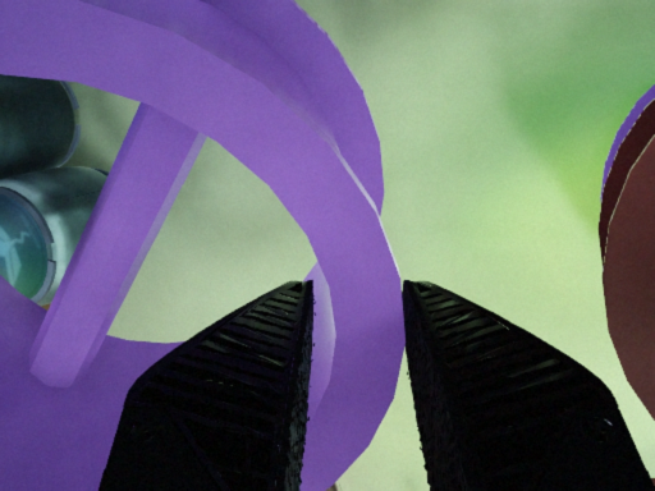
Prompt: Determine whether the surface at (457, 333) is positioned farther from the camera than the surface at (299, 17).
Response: no

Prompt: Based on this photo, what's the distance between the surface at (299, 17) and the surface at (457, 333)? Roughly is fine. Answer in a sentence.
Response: Measured point to point, the surface at (299, 17) and the surface at (457, 333) are 0.09 m apart.

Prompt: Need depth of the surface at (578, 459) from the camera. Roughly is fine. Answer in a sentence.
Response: Measured from the camera, the surface at (578, 459) is 0.10 m away.

